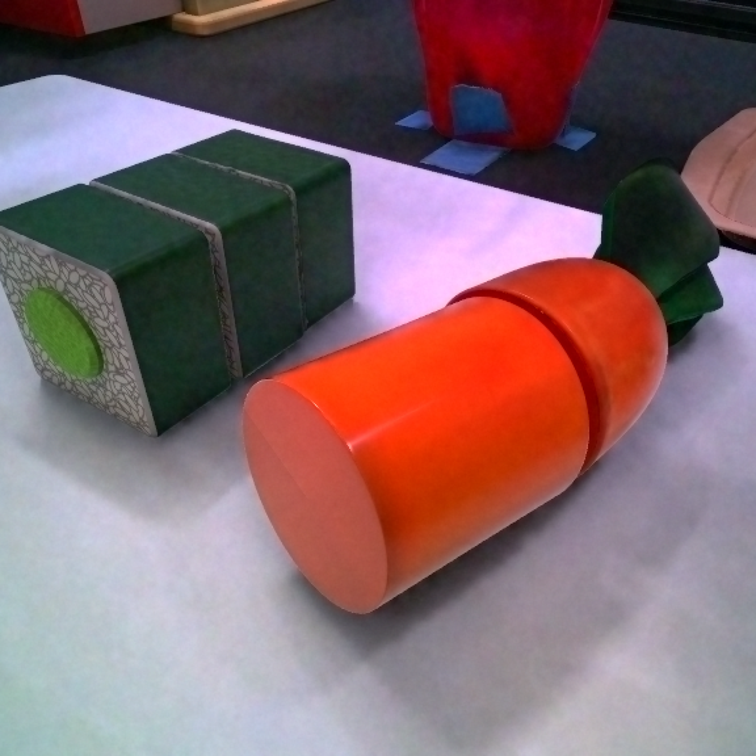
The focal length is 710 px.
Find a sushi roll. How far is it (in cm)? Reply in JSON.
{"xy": [135, 340], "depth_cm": 12.6}
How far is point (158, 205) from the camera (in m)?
0.139
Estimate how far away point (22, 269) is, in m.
0.131
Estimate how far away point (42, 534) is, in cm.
12.2
